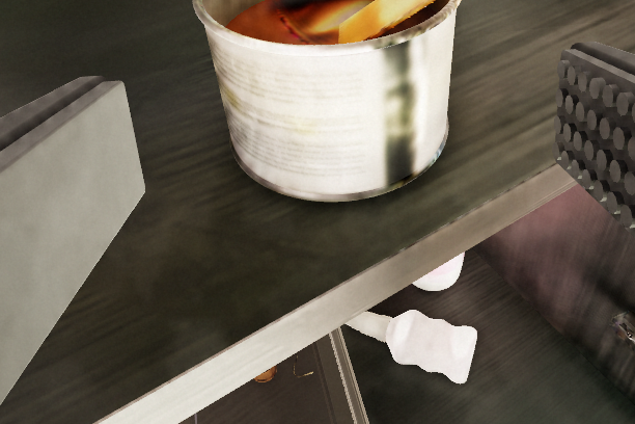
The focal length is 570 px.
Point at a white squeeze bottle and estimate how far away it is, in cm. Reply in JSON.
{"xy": [459, 343], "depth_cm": 46.6}
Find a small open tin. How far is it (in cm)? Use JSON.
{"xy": [305, 114], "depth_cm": 13.2}
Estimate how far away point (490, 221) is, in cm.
15.5
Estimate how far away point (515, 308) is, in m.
0.515
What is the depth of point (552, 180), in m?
0.163
